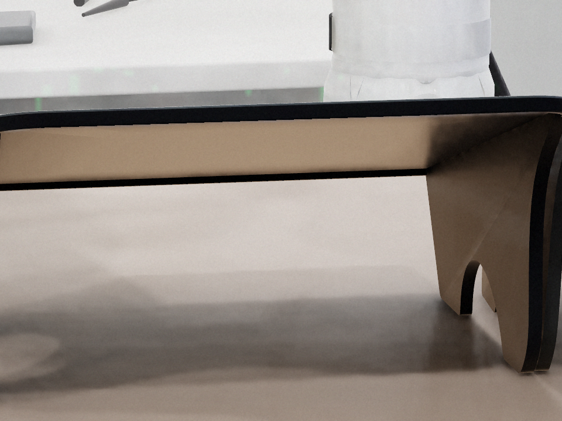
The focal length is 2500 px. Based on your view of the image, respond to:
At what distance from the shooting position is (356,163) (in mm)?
1098

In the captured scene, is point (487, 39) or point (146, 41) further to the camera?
point (146, 41)

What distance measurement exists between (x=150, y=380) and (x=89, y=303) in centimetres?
14.5

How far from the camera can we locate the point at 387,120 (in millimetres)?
923

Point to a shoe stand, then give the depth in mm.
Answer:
(501, 192), 1008 mm

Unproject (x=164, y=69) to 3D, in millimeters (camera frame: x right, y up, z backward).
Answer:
(-98, 119, -2114)

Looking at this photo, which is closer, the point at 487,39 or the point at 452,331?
the point at 452,331

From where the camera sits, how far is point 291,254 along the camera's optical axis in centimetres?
123.7

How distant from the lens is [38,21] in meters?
2.448

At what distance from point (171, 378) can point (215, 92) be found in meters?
1.443

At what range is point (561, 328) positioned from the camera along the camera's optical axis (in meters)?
1.076

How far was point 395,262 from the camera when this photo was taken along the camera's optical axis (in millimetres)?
1216

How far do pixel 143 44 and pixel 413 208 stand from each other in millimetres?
933

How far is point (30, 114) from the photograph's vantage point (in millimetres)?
867

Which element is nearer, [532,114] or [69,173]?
[532,114]

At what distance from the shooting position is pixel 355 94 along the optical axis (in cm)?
171.8

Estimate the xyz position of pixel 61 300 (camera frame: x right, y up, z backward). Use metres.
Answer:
(-0.100, -0.041, -1.140)

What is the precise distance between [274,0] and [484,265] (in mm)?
1604
